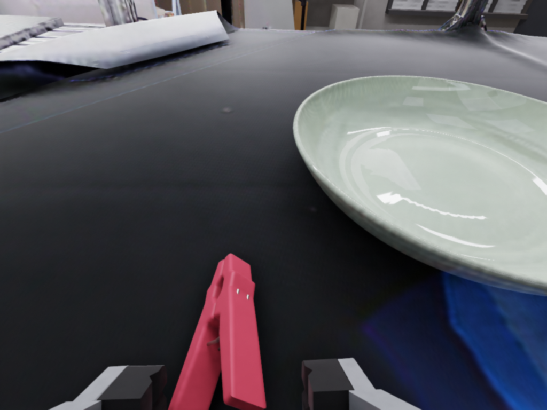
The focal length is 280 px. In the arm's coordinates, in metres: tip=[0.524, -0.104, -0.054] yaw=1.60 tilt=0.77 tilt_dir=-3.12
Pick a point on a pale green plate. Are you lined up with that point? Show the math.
Pale green plate: at (452, 193)
Spot straight below the gripper: (237, 396)
Error right in the image ≈ 0.123 m
Error up in the image ≈ 0.096 m
Image right, in the arm's axes = (cos(yaw), sin(yaw)) = (cos(1.60), sin(1.60)) = (-0.029, 1.000)
Image up, in the arm's axes = (-sin(yaw), cos(yaw)) = (-1.000, -0.029)
Move = error right × image right + error up × image up = 0.123 × (-0.029, 1.000) + 0.096 × (-1.000, -0.029) = (-0.100, 0.120) m
New position = tip + move = (0.524, -0.104) + (-0.100, 0.120) = (0.424, 0.016) m
Length of the move = √((-0.100)² + 0.120²) = 0.156 m
Lined up (within 0.02 m)? 0.156 ≥ 0.02, so no
